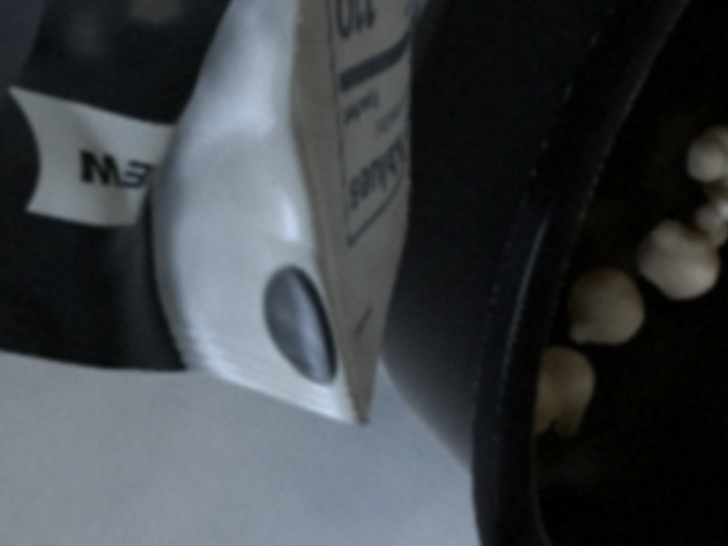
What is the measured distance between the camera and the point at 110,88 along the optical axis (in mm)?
272

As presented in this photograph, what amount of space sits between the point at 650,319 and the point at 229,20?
0.815 feet

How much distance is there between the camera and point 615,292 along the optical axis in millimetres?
478

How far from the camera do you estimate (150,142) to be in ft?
0.902

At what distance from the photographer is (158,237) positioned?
0.290m

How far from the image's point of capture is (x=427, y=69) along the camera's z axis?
0.403 m

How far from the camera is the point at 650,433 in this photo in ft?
1.638

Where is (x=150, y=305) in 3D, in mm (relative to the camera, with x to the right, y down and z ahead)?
(-25, 4, 289)

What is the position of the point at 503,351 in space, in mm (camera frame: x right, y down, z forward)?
(21, 12, 375)

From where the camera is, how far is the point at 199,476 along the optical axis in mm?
422

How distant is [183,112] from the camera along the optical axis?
278 millimetres

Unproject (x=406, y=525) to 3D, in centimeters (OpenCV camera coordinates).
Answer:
(0.8, 4.9, 48.5)

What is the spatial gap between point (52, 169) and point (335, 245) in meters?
0.042

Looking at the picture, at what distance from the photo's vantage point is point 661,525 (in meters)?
0.480
